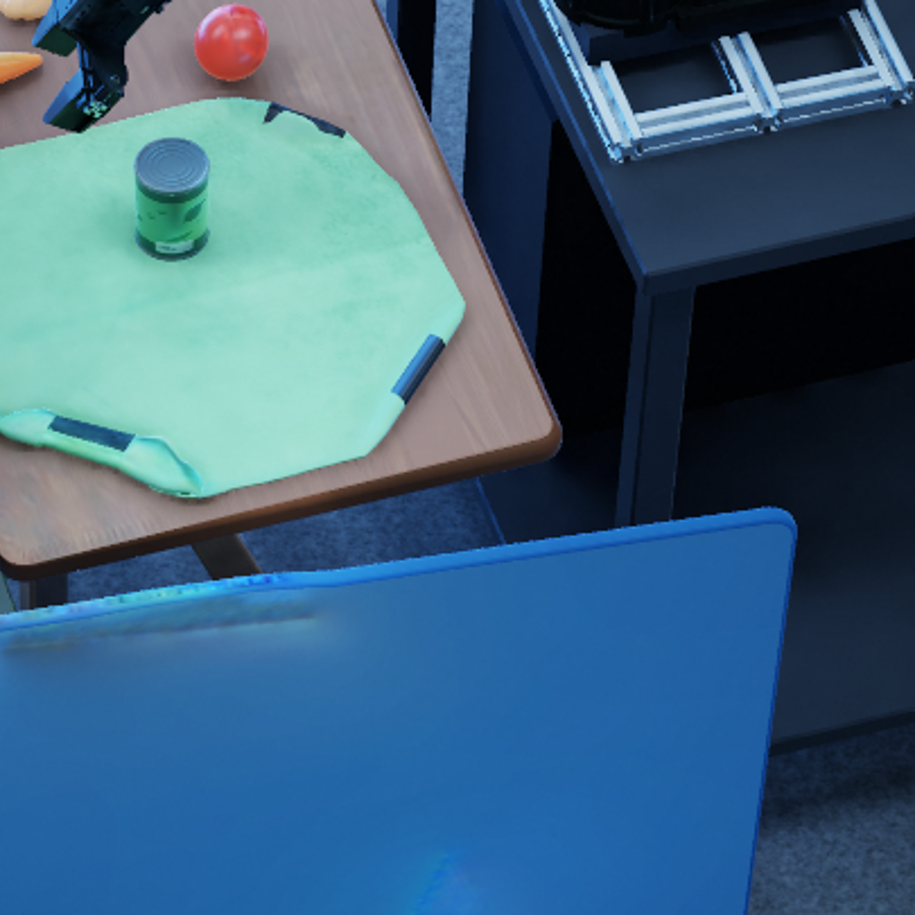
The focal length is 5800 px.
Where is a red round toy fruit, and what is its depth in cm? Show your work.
Pixel: (240, 50)
Edge pixels: (194, 42), (268, 42)
Apparent size = 268 - 194 = 74 px
True size ≈ 4.5 cm
Depth = focal length * true size / apparent size = 5800 * 4.5 / 74 = 352.7 cm
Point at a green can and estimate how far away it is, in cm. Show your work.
Pixel: (172, 175)
Edge pixels: (171, 138), (171, 261)
Apparent size = 261 - 138 = 123 px
True size ≈ 7.4 cm
Depth = focal length * true size / apparent size = 5800 * 7.4 / 123 = 348.9 cm
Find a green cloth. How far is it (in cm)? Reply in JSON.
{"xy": [21, 245], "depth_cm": 345.1}
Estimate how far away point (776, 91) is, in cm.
354.0
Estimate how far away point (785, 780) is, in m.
4.066
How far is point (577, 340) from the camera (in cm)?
398.9
